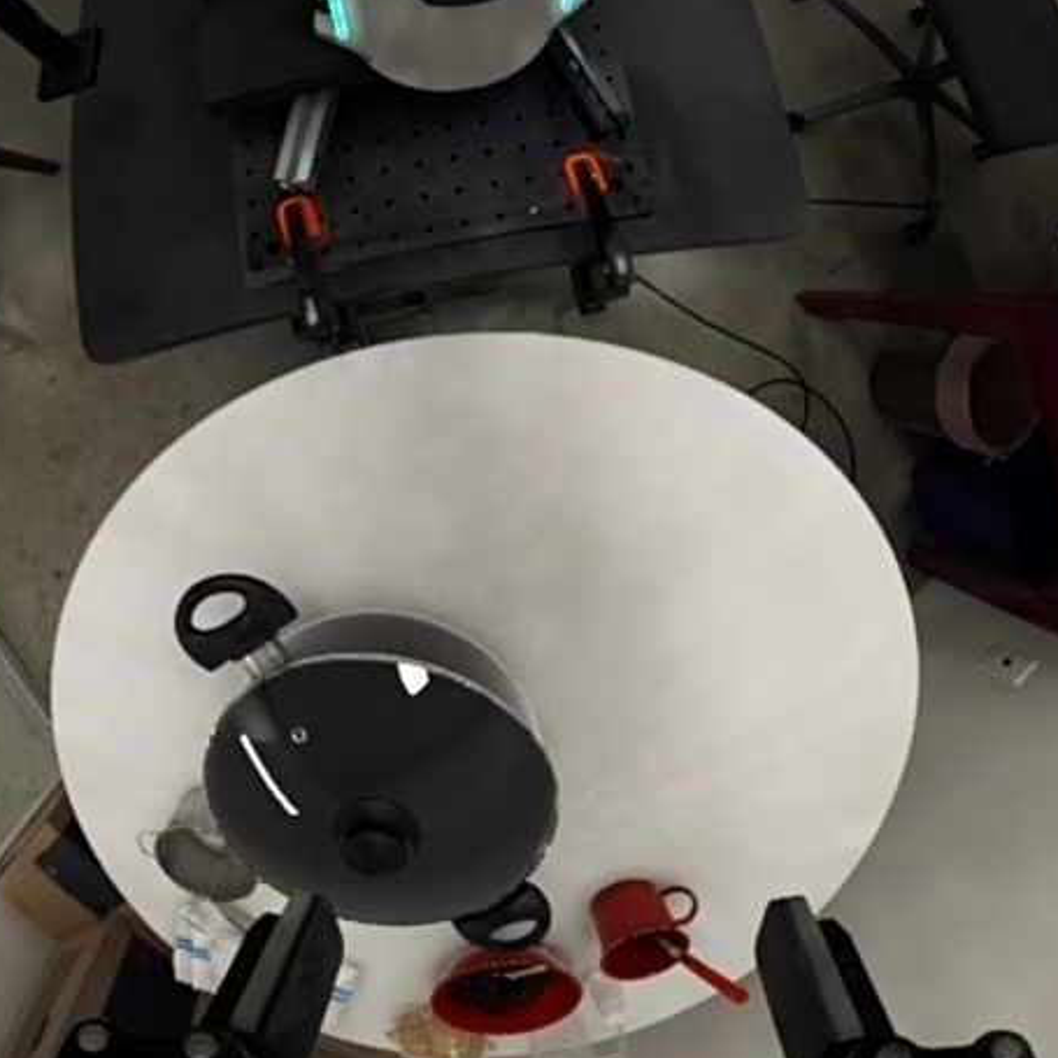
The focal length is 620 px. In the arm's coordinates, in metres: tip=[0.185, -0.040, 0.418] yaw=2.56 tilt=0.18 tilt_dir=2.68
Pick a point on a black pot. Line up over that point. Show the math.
Black pot: at (247, 640)
Going straight down, the gripper lands at: (471, 515)
Offset right in the picture ~ -0.146 m
Offset up in the picture ~ -0.051 m
Picture right, in the arm's axes = (cos(yaw), sin(yaw)) = (cos(2.56), sin(2.56)) = (-0.836, 0.549)
Picture up, in the arm's axes = (-sin(yaw), cos(yaw)) = (-0.549, -0.836)
Move = offset right * picture right + offset up * picture up = -0.146 * (-0.836, 0.549) + (-0.051) * (-0.549, -0.836) = (0.150, -0.038) m
Goal = tip + move = (0.185, -0.040) + (0.150, -0.038) = (0.335, -0.078) m
Distance to move = sqrt(0.150**2 + (-0.038)**2) = 0.155 m
Lined up already (within 0.02 m)? 0.155 >= 0.02, so no
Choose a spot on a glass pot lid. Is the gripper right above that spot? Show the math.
Glass pot lid: at (459, 801)
Going straight down, the gripper lands at: (471, 515)
Offset right in the picture ~ -0.022 m
Offset up in the picture ~ -0.158 m
Picture right, in the arm's axes = (cos(yaw), sin(yaw)) = (cos(2.56), sin(2.56)) = (-0.836, 0.549)
Picture up, in the arm's axes = (-sin(yaw), cos(yaw)) = (-0.549, -0.836)
Move = offset right * picture right + offset up * picture up = -0.022 * (-0.836, 0.549) + (-0.158) * (-0.549, -0.836) = (0.105, 0.120) m
Goal = tip + move = (0.185, -0.040) + (0.105, 0.120) = (0.290, 0.080) m
Distance to move = sqrt(0.105**2 + 0.120**2) = 0.159 m
Lined up (within 0.02 m)? 0.159 >= 0.02, so no
